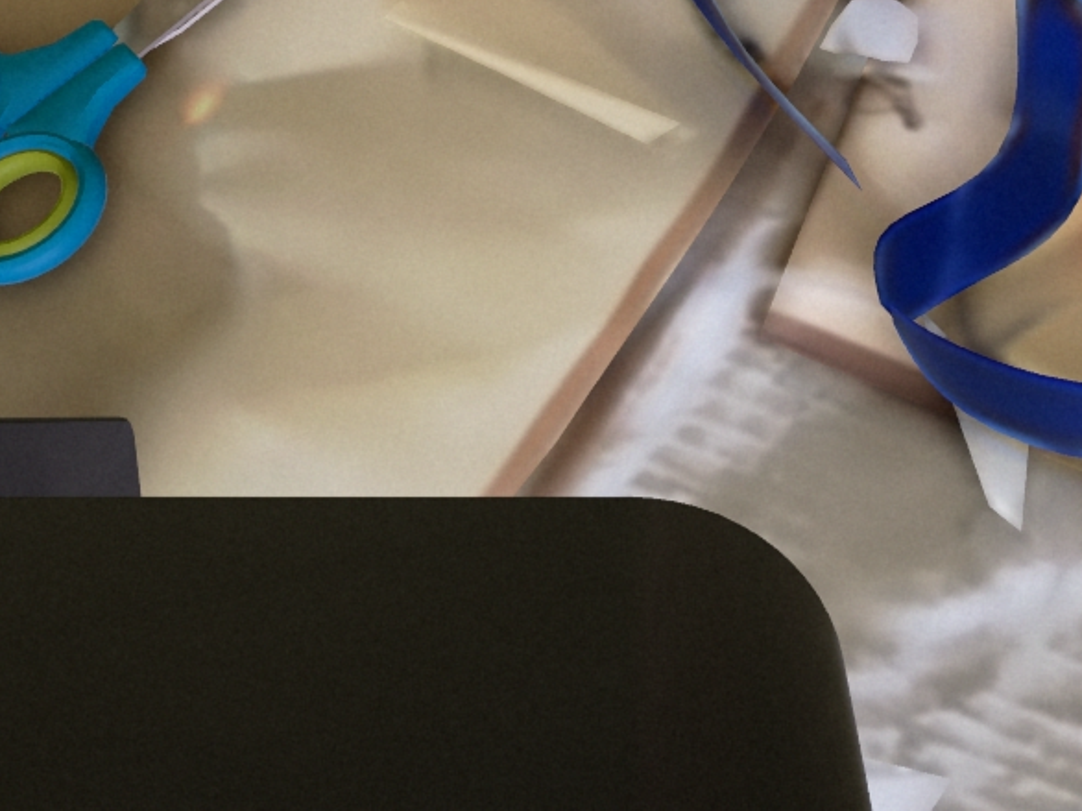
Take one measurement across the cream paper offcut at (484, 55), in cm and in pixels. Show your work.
Actual size ≈ 7.2 cm
Endpoints: (387, 13), (662, 133)
Size in the image = √((662 − 387)² + (133 − 13)²) = 300 px
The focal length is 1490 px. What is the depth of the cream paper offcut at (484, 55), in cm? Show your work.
Depth = focal length × actual size / size in the image = 1490 × 7.2 / 300 = 35.8 cm
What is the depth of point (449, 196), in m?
0.329
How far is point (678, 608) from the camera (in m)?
0.034
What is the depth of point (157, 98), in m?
0.340
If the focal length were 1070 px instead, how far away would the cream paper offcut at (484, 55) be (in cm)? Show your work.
Depth = focal length × actual size / size in the image = 1070 × 7.2 / 300 = 25.7 cm
